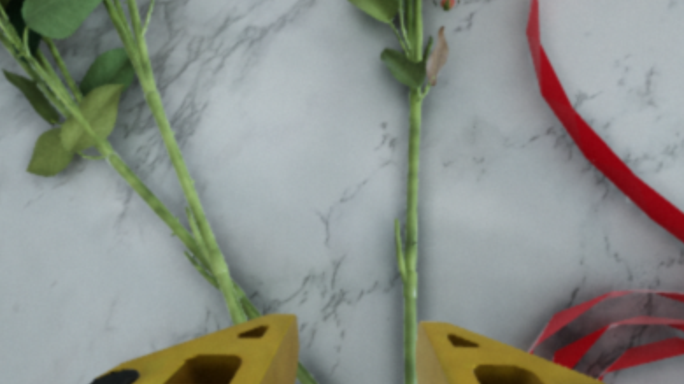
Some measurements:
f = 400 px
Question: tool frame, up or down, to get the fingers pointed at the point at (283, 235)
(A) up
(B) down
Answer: (B)

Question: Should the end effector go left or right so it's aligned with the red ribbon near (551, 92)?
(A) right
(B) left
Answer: (A)

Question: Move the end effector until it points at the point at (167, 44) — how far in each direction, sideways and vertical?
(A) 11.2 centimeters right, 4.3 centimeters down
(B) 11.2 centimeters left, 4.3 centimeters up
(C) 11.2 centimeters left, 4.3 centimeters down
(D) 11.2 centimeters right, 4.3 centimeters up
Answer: (B)

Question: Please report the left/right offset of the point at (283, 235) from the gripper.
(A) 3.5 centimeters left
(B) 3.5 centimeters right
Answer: (A)

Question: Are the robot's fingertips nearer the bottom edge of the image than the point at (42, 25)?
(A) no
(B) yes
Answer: (B)

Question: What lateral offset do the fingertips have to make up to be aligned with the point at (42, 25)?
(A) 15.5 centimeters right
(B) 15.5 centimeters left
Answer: (B)

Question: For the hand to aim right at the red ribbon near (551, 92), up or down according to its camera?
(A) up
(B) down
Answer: (A)

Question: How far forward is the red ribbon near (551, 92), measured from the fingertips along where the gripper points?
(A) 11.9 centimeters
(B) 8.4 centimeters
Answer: (A)

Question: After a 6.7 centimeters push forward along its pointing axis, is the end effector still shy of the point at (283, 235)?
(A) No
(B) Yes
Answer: (B)

